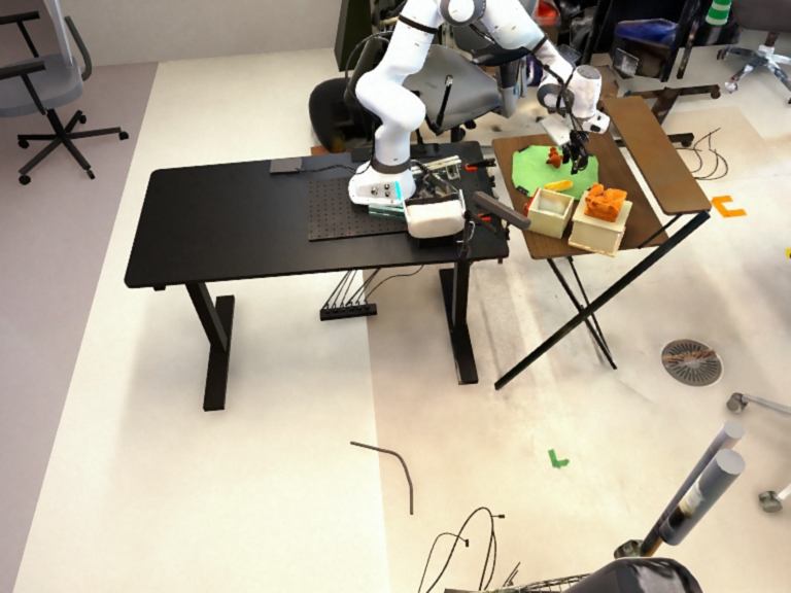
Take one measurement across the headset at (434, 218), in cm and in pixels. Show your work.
Actual span ≈ 12.0 cm
Opposite edges: (432, 197), (437, 236)
Span in pixels = √((437 - 432)² + (236 - 197)²) = 39 px
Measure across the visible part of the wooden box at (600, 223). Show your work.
Actual span ≈ 15.6 cm
Opposite edges: (573, 216), (625, 230)
Span in pixels = √((625 - 573)² + (230 - 216)²) = 54 px
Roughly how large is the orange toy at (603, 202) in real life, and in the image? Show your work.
Actual span ≈ 10.5 cm
Opposite edges: (586, 197), (620, 208)
Span in pixels = √((620 - 586)² + (208 - 197)²) = 36 px
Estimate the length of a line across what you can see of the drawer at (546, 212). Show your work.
Actual span ≈ 14.9 cm
Opposite edges: (524, 206), (569, 218)
Span in pixels = √((569 - 524)² + (218 - 206)²) = 47 px
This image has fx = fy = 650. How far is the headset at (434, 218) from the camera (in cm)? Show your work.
Distance = focal length × actual span / span in pixels = 650 × 12.0 / 39 = 200.0 cm
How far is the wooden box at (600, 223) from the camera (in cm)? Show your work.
Distance = focal length × actual span / span in pixels = 650 × 15.6 / 54 = 187.8 cm
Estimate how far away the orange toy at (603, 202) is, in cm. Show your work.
Distance = focal length × actual span / span in pixels = 650 × 10.5 / 36 = 189.6 cm
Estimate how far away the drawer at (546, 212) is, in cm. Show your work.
Distance = focal length × actual span / span in pixels = 650 × 14.9 / 47 = 206.1 cm
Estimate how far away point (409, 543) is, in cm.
219.4
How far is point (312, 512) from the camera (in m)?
2.285
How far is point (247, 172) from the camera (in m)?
2.376
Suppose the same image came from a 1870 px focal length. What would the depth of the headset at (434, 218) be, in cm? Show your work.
Distance = focal length × actual span / span in pixels = 1870 × 12.0 / 39 = 575.4 cm
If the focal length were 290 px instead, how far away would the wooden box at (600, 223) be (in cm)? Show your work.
Distance = focal length × actual span / span in pixels = 290 × 15.6 / 54 = 83.8 cm
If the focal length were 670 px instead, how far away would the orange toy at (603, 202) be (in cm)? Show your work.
Distance = focal length × actual span / span in pixels = 670 × 10.5 / 36 = 195.4 cm
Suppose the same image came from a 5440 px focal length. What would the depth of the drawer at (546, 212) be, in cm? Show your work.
Distance = focal length × actual span / span in pixels = 5440 × 14.9 / 47 = 1724.6 cm
